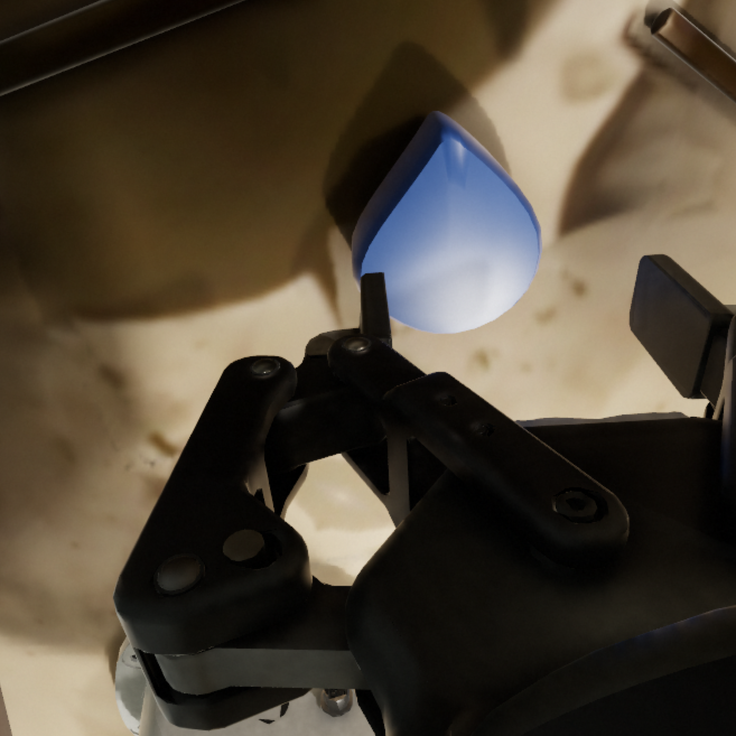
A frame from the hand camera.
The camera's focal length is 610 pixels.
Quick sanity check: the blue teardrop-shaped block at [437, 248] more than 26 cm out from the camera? no
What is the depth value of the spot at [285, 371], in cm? 11.4 cm
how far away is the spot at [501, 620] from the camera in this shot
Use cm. 6.9 cm
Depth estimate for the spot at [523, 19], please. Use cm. 19.2 cm
